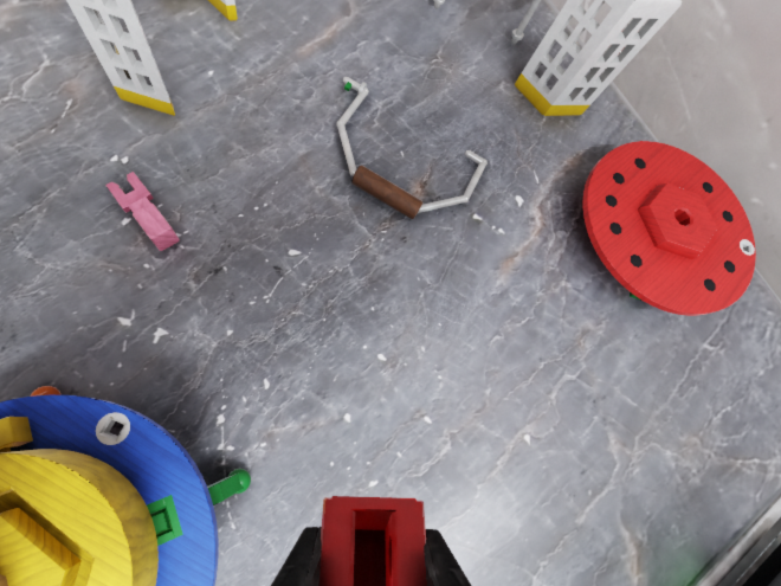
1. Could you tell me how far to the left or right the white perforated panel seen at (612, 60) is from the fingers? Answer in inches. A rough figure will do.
Right 8 in
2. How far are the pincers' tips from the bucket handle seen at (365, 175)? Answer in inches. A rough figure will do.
Roughly 11 in
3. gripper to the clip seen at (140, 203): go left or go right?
Left
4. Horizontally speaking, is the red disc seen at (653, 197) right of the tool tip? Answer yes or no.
Yes
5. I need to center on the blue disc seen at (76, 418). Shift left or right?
Left
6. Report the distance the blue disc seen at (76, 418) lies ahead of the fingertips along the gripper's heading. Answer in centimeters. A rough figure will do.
Roughly 9 cm
